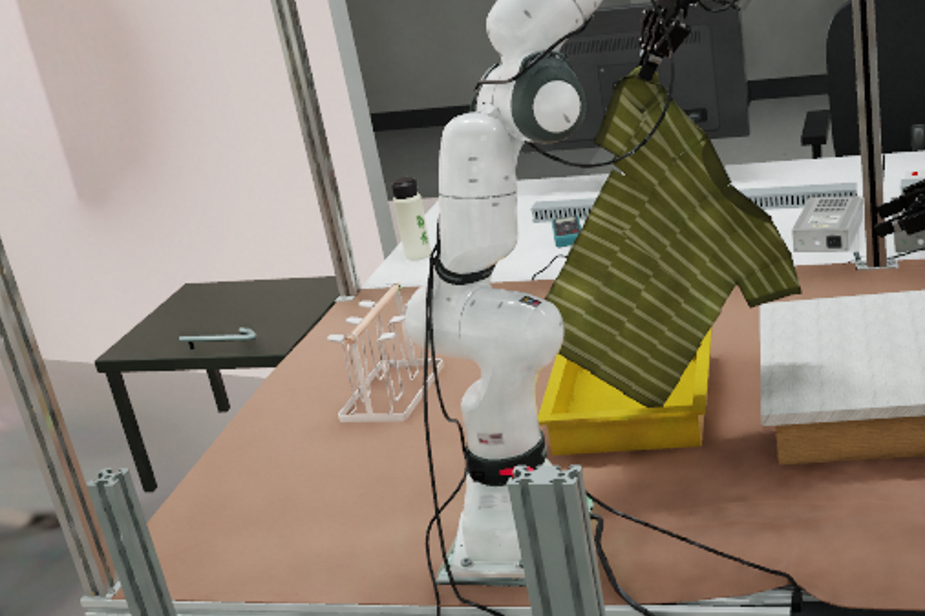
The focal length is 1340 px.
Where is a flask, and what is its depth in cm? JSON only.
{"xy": [412, 229], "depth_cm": 322.7}
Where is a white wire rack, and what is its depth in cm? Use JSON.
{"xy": [386, 298], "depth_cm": 256.4}
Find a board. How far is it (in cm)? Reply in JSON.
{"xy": [847, 350], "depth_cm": 223.8}
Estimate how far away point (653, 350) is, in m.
2.197
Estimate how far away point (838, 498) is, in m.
2.030
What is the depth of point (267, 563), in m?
2.107
